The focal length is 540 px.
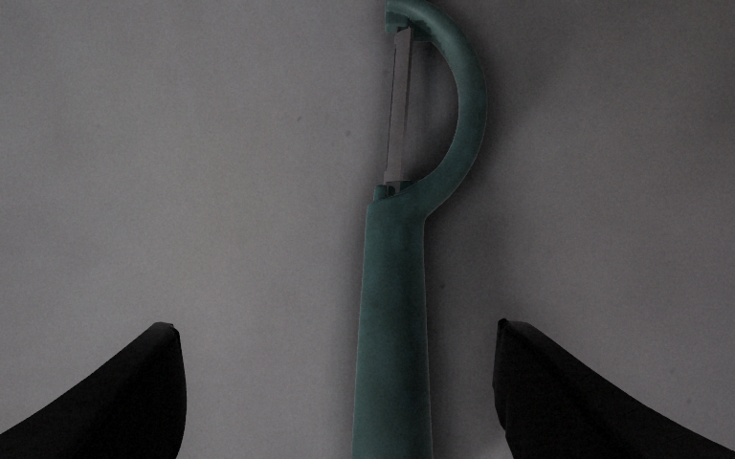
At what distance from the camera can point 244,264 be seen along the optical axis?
7.01 inches

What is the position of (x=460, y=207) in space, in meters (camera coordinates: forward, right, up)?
(0.172, 0.030, 0.007)

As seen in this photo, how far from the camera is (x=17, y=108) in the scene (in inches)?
7.59

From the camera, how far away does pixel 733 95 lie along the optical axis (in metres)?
0.167

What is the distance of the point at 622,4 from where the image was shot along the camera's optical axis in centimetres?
17.3

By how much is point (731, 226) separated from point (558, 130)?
5.8 centimetres

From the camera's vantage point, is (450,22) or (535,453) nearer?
(535,453)

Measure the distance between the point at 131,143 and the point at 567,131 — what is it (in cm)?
14.5

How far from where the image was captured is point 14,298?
7.30 inches

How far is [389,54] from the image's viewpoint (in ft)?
0.590

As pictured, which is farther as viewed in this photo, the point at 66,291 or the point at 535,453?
the point at 66,291

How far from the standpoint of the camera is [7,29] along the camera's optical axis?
19.6 centimetres

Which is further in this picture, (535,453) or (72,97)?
(72,97)

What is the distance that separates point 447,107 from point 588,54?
0.047 metres

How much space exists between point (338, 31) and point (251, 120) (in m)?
0.042

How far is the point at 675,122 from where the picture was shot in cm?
16.8

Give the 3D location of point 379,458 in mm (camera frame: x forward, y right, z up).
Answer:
(147, 3, -62)

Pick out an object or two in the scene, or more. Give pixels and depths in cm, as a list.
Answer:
- teal peeler (390, 340): 15.1 cm
